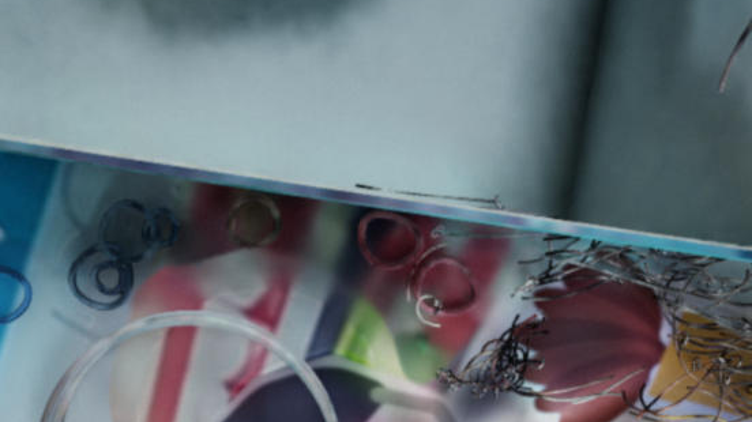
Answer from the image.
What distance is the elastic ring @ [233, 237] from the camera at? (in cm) 20
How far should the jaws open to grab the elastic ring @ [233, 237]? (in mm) 15
